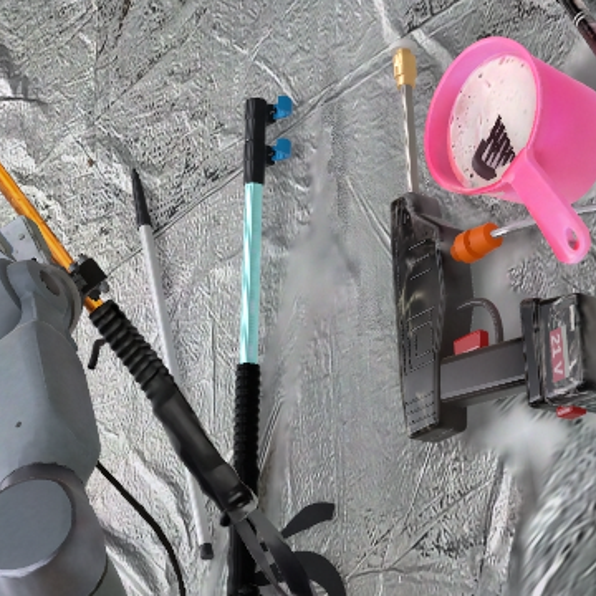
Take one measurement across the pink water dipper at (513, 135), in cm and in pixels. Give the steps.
Physical size ~ 16.8 cm
Opposite edges: (437, 87), (592, 185)
Size in the image = sqrt((592 - 437)**2 + (185 - 87)**2) = 183 px
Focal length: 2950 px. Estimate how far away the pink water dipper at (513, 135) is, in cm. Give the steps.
Distance from the camera = focal length * physical size / size in the image = 2950 * 16.8 / 183 = 270.8 cm
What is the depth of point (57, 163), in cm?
331.1
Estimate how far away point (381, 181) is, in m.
2.884
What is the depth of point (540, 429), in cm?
264.9
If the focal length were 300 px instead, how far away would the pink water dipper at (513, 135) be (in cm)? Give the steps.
Distance from the camera = focal length * physical size / size in the image = 300 * 16.8 / 183 = 27.5 cm
